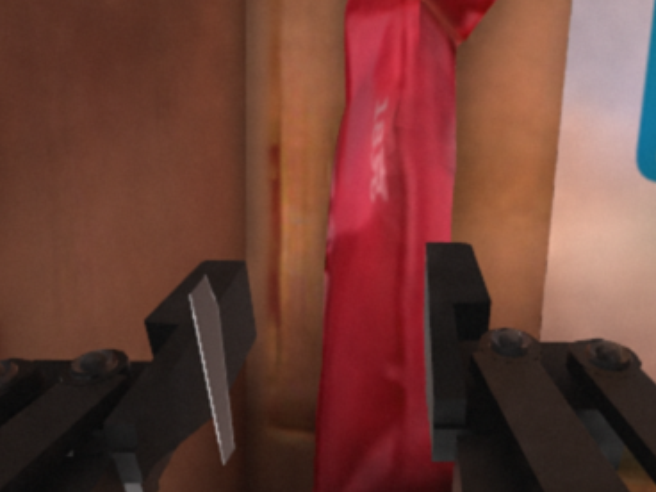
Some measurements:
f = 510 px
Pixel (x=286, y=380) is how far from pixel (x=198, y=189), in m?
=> 0.076
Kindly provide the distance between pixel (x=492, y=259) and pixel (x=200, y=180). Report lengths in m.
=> 0.093
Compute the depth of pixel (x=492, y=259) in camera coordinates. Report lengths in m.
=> 0.161
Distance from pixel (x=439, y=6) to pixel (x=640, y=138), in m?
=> 0.073
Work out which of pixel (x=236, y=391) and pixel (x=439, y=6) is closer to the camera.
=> pixel (x=439, y=6)
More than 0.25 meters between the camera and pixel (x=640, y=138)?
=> No.
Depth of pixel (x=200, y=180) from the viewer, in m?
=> 0.152
